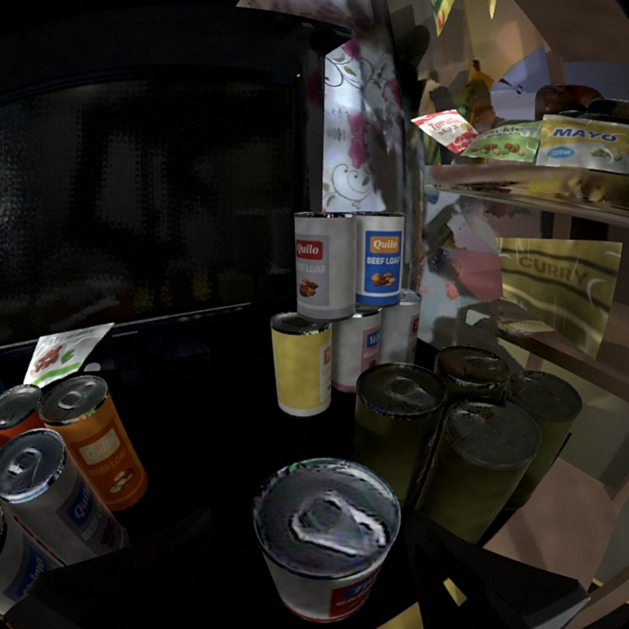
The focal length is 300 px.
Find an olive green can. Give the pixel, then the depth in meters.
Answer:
[399, 424], 0.141 meters

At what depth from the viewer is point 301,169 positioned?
31.9 centimetres

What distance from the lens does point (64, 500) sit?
0.088 meters

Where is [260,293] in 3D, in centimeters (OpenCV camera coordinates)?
(-6.3, -2.4, 34.9)

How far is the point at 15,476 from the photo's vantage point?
78 millimetres

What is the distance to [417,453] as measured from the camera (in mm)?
150

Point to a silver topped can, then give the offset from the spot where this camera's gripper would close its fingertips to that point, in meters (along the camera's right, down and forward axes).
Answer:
[305, 551], offset (-0.001, -0.006, -0.022)

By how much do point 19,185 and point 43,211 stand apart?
4.4cm

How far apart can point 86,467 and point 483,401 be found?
9.49 inches

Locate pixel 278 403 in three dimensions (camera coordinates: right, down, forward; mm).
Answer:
(-35, 86, 282)

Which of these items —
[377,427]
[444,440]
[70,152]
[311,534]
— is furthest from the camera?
[70,152]

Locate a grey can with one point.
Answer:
[319, 232]

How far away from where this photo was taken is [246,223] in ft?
1.031

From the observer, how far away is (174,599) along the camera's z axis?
6.3 cm

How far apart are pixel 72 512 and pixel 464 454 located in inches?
7.41

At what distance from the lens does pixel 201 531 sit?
0.085m

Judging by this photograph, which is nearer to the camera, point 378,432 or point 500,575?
point 500,575

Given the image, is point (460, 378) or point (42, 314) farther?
point (42, 314)

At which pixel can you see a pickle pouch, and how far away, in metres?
(505,137), 0.259 metres

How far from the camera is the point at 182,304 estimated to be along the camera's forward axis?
305 millimetres

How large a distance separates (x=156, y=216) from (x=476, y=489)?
33.2 cm
